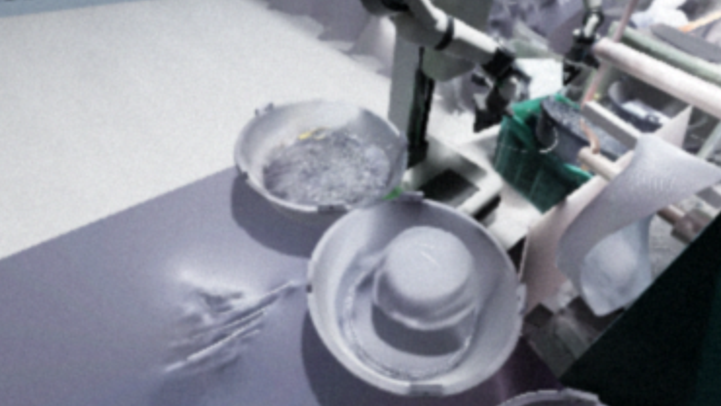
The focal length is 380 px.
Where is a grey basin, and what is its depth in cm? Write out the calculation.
Location: (490, 354)
Opposite edges: (338, 220), (492, 375)
Apparent size = sqrt((492 - 338)^2 + (375 - 220)^2) = 218 px
True size: about 38.9 cm
Depth = focal length * true size / apparent size = 380 * 38.9 / 218 = 67.8 cm
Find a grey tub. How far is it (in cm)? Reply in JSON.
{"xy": [273, 123], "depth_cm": 97.9}
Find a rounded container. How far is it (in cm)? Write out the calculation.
Location: (451, 303)
Opposite edges: (374, 278), (478, 278)
Apparent size = 478 - 374 = 104 px
True size: about 20.9 cm
Depth = focal length * true size / apparent size = 380 * 20.9 / 104 = 76.4 cm
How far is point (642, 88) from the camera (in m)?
1.708
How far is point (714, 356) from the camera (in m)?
0.547
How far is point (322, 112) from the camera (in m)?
1.042
